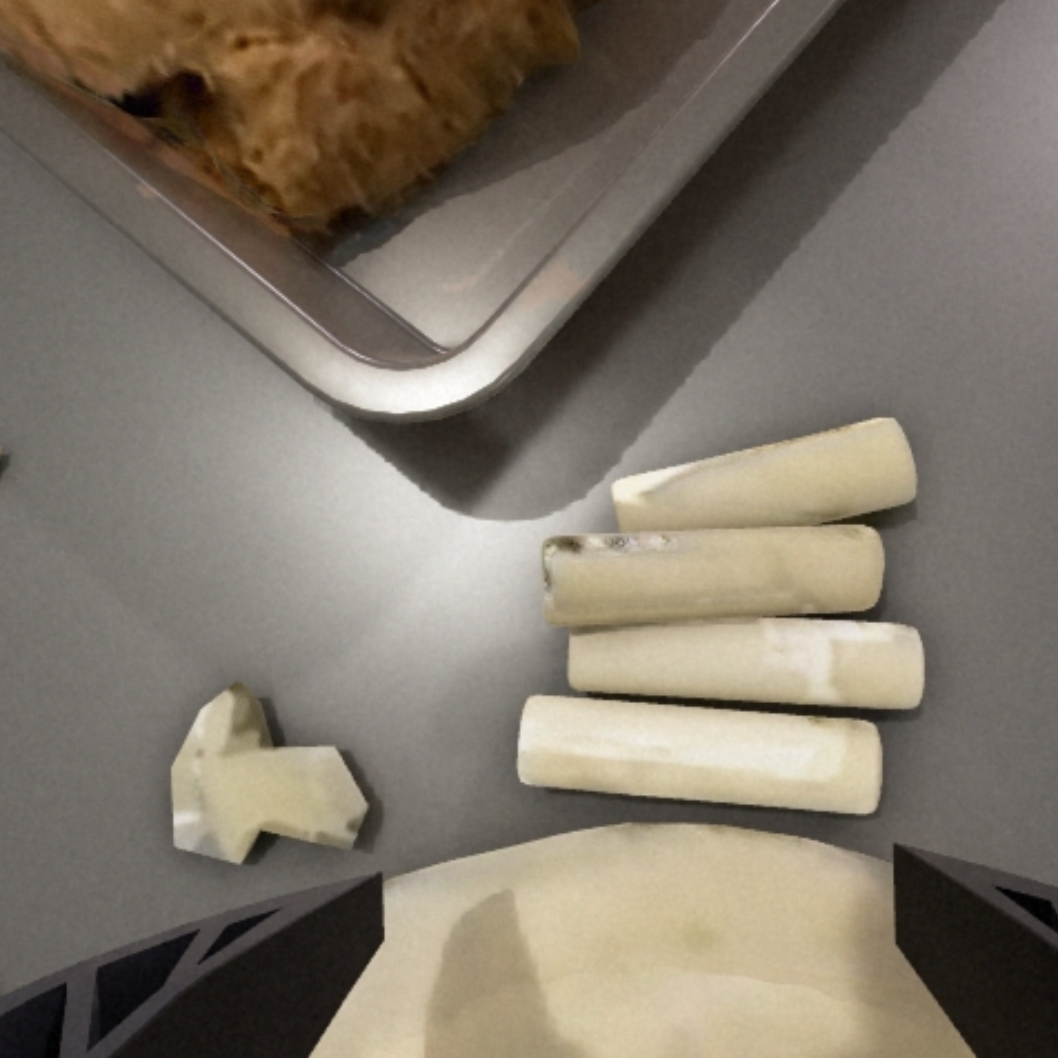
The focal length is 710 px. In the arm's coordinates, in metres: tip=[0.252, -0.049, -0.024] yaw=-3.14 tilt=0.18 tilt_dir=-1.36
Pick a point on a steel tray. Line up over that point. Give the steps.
Steel tray: at (730, 21)
Spot straight below the gripper: (641, 827)
Error right in the picture ≈ 0.032 m
Error up in the picture ≈ 0.215 m
Picture right, in the arm's axes = (cos(yaw), sin(yaw)) = (cos(-3.14), sin(-3.14)) = (-1.000, -0.002)
Picture up, in the arm's axes = (-sin(yaw), cos(yaw)) = (0.002, -1.000)
Move = error right × picture right + error up × picture up = 0.032 × (-1.000, -0.002) + 0.215 × (0.002, -1.000) = (-0.032, -0.215) m
Goal = tip + move = (0.252, -0.049) + (-0.032, -0.215) = (0.220, -0.264) m
Length of the move = √((-0.032)² + (-0.215)²) = 0.217 m
Lined up to begin with (within 0.02 m)? 0.217 ≥ 0.02, so no
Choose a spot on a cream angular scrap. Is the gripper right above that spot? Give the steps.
Cream angular scrap: at (252, 776)
Spot straight below the gripper: (641, 827)
Error right in the picture ≈ -0.092 m
Error up in the picture ≈ 0.010 m
Picture right, in the arm's axes = (cos(yaw), sin(yaw)) = (cos(-3.14), sin(-3.14)) = (-1.000, -0.002)
Picture up, in the arm's axes = (-sin(yaw), cos(yaw)) = (0.002, -1.000)
Move = error right × picture right + error up × picture up = -0.092 × (-1.000, -0.002) + 0.010 × (0.002, -1.000) = (0.092, -0.010) m
Goal = tip + move = (0.252, -0.049) + (0.092, -0.010) = (0.344, -0.059) m
Length of the move = √(0.092² + (-0.010)²) = 0.093 m
Lined up (within 0.02 m)? 0.093 ≥ 0.02, so no
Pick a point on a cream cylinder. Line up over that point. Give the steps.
Cream cylinder: at (583, 563)
Spot straight below the gripper: (641, 827)
Error right in the picture ≈ -0.010 m
Error up in the picture ≈ 0.056 m
Picture right, in the arm's axes = (cos(yaw), sin(yaw)) = (cos(-3.14), sin(-3.14)) = (-1.000, -0.002)
Picture up, in the arm's axes = (-sin(yaw), cos(yaw)) = (0.002, -1.000)
Move = error right × picture right + error up × picture up = -0.010 × (-1.000, -0.002) + 0.056 × (0.002, -1.000) = (0.010, -0.056) m
Goal = tip + move = (0.252, -0.049) + (0.010, -0.056) = (0.262, -0.105) m
Length of the move = √(0.010² + (-0.056)²) = 0.057 m
Lined up to begin with (within 0.02 m)? 0.057 ≥ 0.02, so no
